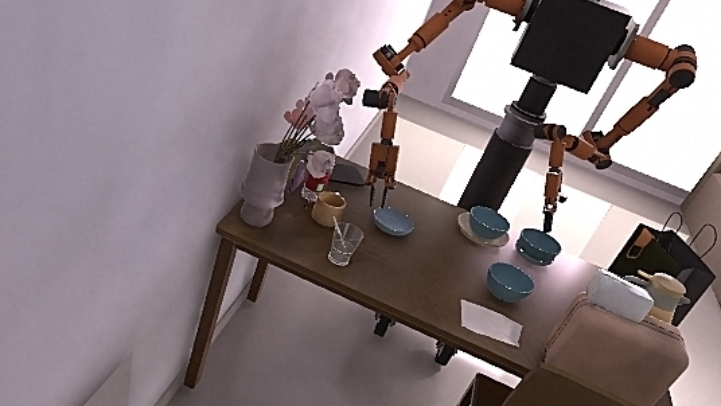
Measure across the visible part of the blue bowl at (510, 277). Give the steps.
Actual size ≈ 13.4 cm
Opposite edges: (487, 273), (529, 294)
Size in the image = √((529 - 487)² + (294 - 273)²) = 47 px
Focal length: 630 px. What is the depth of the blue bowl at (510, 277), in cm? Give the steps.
Distance = focal length · actual size / size in the image = 630 · 13.4 / 47 = 179.6 cm
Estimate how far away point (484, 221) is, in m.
2.224
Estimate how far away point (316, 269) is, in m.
1.767
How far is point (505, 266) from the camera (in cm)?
194.9
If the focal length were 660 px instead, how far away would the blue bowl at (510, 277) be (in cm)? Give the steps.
Distance = focal length · actual size / size in the image = 660 · 13.4 / 47 = 188.2 cm
